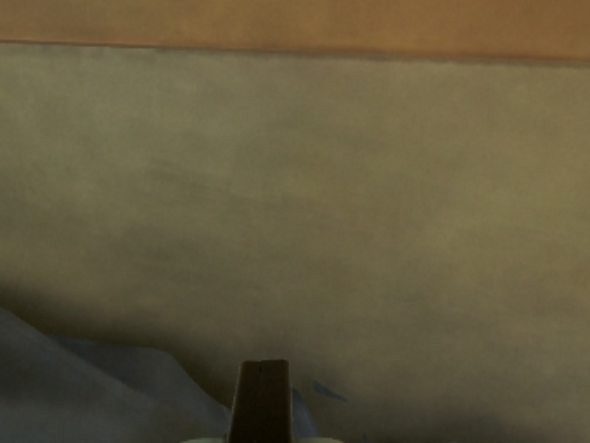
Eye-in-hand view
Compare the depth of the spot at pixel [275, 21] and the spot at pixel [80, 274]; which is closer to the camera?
spot at pixel [275, 21]
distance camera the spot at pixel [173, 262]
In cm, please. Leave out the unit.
16.0
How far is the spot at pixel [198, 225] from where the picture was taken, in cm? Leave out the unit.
15.5
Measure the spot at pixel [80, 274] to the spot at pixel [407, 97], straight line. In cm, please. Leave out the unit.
9.0
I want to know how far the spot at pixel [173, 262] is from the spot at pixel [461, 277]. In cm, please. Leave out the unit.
6.9
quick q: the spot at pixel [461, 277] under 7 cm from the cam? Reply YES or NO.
NO.
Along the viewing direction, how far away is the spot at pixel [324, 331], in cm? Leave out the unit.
16.6
